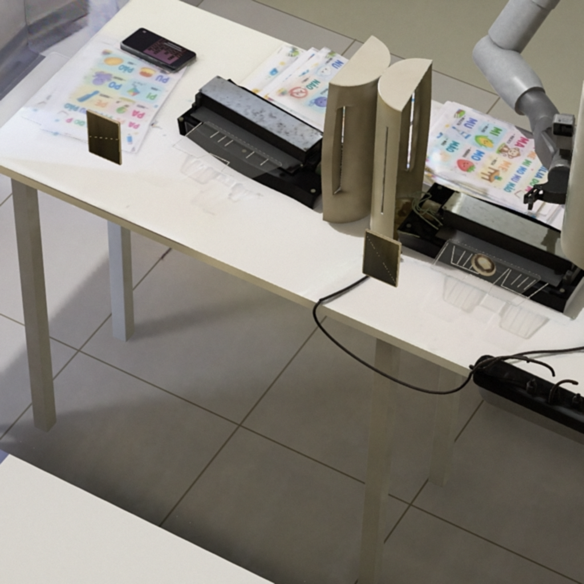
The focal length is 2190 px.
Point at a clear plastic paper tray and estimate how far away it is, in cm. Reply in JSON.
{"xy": [502, 280], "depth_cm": 425.3}
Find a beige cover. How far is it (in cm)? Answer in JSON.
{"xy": [388, 159], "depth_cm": 423.0}
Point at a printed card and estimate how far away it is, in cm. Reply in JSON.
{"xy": [268, 66], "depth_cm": 477.0}
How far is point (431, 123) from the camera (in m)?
4.614
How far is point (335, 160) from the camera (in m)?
4.313
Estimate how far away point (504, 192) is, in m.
4.469
